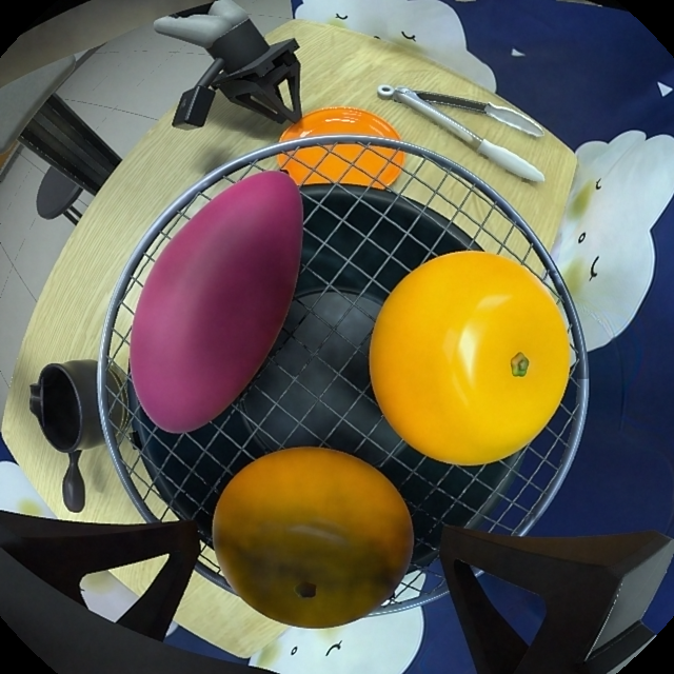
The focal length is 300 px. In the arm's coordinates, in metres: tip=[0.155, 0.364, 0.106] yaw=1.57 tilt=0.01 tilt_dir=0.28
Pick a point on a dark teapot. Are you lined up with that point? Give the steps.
Dark teapot: pixel (57, 408)
Spot straight below the gripper: (322, 500)
Gap right in the image ≈ -0.340 m
Gap up in the image ≈ 0.000 m
Image right, in the arm's axes = (cos(yaw), sin(yaw)) = (cos(1.57), sin(1.57)) = (0.001, 1.000)
Image up, in the arm's axes = (-sin(yaw), cos(yaw)) = (-1.000, 0.001)
Move = gap right × image right + gap up × image up = -0.340 × (0.001, 1.000) + 0.000 × (-1.000, 0.001) = (0.000, -0.340) m
Goal = tip + move = (0.155, 0.364) + (0.000, -0.340) = (0.155, 0.024) m
Distance to move = √(0.000² + (-0.340)²) = 0.340 m
Lined up (within 0.02 m)? 0.340 ≥ 0.02, so no
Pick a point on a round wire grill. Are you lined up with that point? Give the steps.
Round wire grill: pixel (112, 310)
Spot straight below the gripper: (322, 500)
Gap right in the image ≈ -0.112 m
Gap up in the image ≈ 0.092 m
Image right, in the arm's axes = (cos(yaw), sin(yaw)) = (cos(1.57), sin(1.57)) = (0.001, 1.000)
Image up, in the arm's axes = (-sin(yaw), cos(yaw)) = (-1.000, 0.001)
Move = gap right × image right + gap up × image up = -0.112 × (0.001, 1.000) + 0.092 × (-1.000, 0.001) = (-0.092, -0.112) m
Goal = tip + move = (0.155, 0.364) + (-0.092, -0.112) = (0.063, 0.252) m
Distance to move = √((-0.092)² + (-0.112)²) = 0.145 m
Lined up (within 0.02 m)? 0.145 ≥ 0.02, so no
